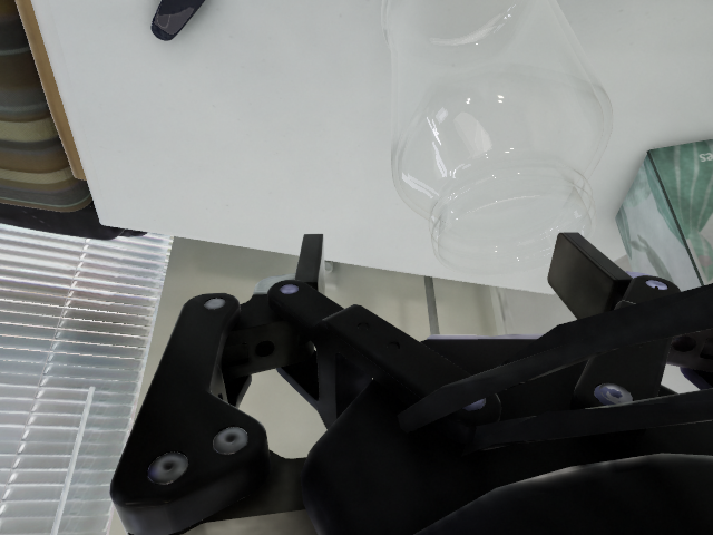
Let me know the depth of the spot at pixel (192, 295). No need to be exact. Answer in a sentence.
Answer: The spot at pixel (192, 295) is at a depth of 85 centimeters.
Tell me how far it is between the spot at pixel (243, 114) and the spot at pixel (393, 291). No need to be exact. Answer in a sentence.
Answer: Taking depth into account, the spot at pixel (243, 114) and the spot at pixel (393, 291) are 74 centimeters apart.
Looking at this photo, what's the depth of the spot at pixel (393, 291)? No need to be exact. Answer in a sentence.
Answer: The z-distance from the camera to the spot at pixel (393, 291) is 102 centimeters.
depth of the spot at pixel (674, 497)
No need to be exact. Answer in a sentence.
Answer: Measured from the camera, the spot at pixel (674, 497) is 4 centimeters away.
Next: depth of the spot at pixel (243, 114) minus depth of the spot at pixel (549, 469). No need to be exact. Answer in a sentence.
Answer: The camera's distance to the spot at pixel (243, 114) is greater than its distance to the spot at pixel (549, 469) by 25 centimeters.
How much distance separates the camera from the spot at pixel (340, 424)? No need to be exact. Answer in a sentence.
Answer: The distance from the camera to the spot at pixel (340, 424) is 8 centimeters.
Let me know the depth of the spot at pixel (132, 433). No need to be exact. Answer in a sentence.
Answer: The photo places the spot at pixel (132, 433) at a depth of 7 centimeters.
